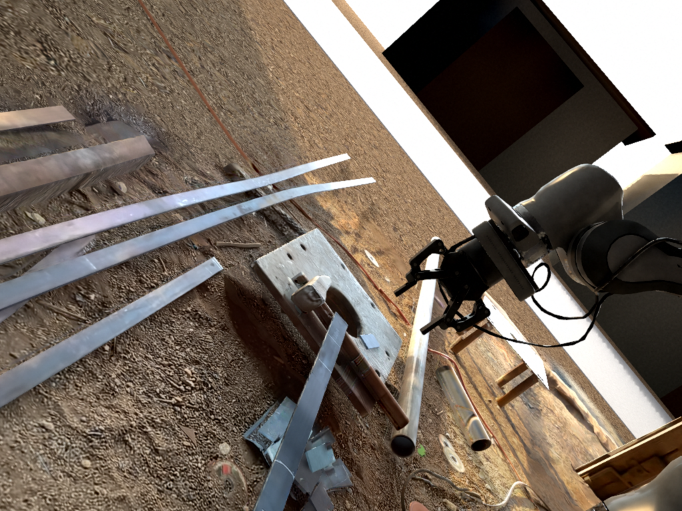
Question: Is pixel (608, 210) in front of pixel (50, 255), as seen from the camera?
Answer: no

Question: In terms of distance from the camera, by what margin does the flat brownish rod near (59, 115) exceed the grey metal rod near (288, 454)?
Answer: 10.0 inches

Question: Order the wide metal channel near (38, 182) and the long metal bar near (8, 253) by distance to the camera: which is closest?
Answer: the long metal bar

